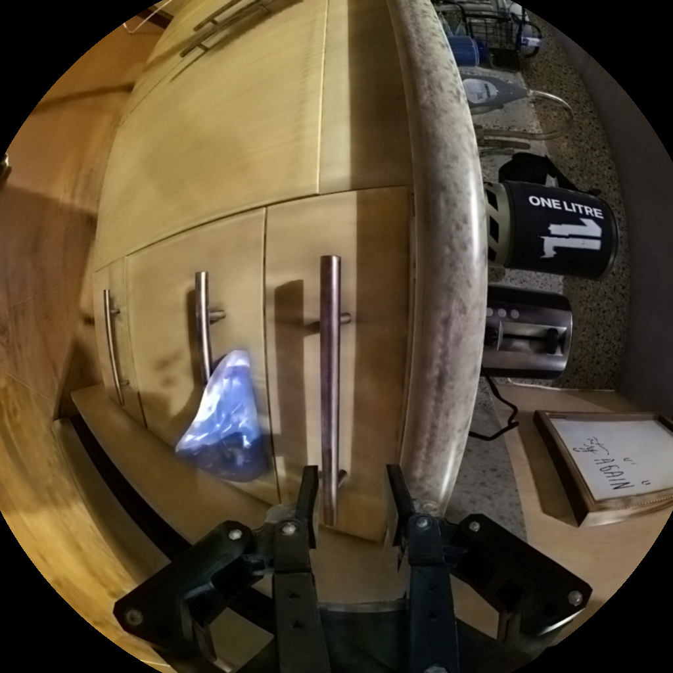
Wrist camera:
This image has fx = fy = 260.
nearer item, the drawer at pixel 108,293 vs the blue crumpled plastic bag at pixel 219,442: The blue crumpled plastic bag
the small whiteboard at pixel 602,457 depth estimate: 22.6 centimeters
sensor-to-pixel 77,194 distance: 38.4 centimeters
greater camera distance (pixel 345,119, pixel 399,489): Pixel 345,119
closer one (the black container at pixel 558,228, pixel 150,213): The black container at pixel 558,228
farther one between pixel 580,405 and pixel 398,405: Pixel 580,405
measured depth of pixel 332,551: 19.2 centimeters
direct distance the black container at pixel 558,228–the drawer at pixel 108,293: 61.1 centimeters
